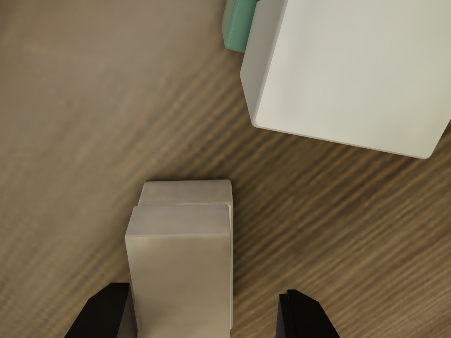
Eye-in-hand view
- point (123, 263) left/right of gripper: Left.
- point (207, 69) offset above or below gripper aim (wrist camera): 2.8 inches up.
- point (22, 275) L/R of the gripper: Left.
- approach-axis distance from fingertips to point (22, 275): 1.0 inches.
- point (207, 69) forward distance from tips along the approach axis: 1.1 inches.
